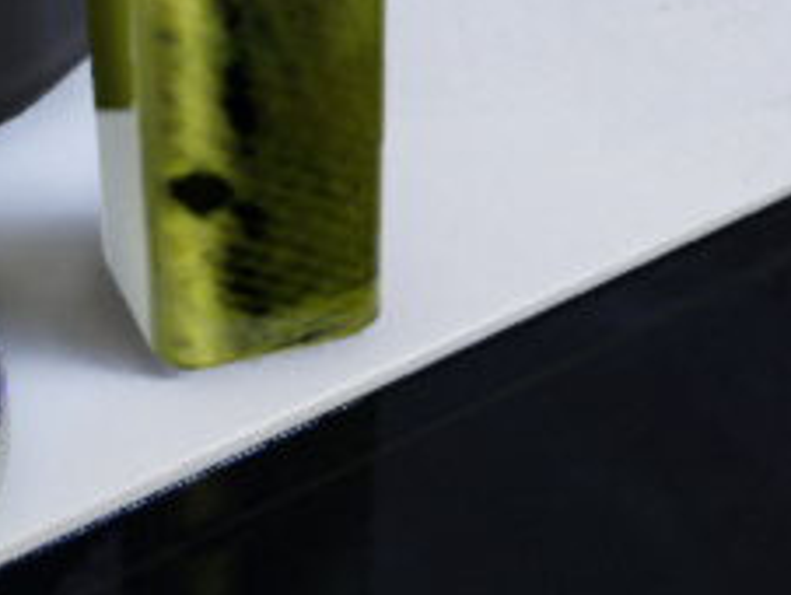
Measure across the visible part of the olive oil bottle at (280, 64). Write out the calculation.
True size ≈ 6.9 cm
Edge pixels: (91, 64), (385, 64)
Size in pixels = 385 − 91 = 294 px
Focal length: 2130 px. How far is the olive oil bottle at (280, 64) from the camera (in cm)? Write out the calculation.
Depth = focal length × true size ÷ size in pixels = 2130 × 6.9 ÷ 294 = 50.0 cm
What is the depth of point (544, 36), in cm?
61.9
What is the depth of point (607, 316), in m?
0.507
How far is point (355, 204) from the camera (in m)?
0.480
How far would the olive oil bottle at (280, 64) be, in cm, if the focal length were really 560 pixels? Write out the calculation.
Depth = focal length × true size ÷ size in pixels = 560 × 6.9 ÷ 294 = 13.1 cm
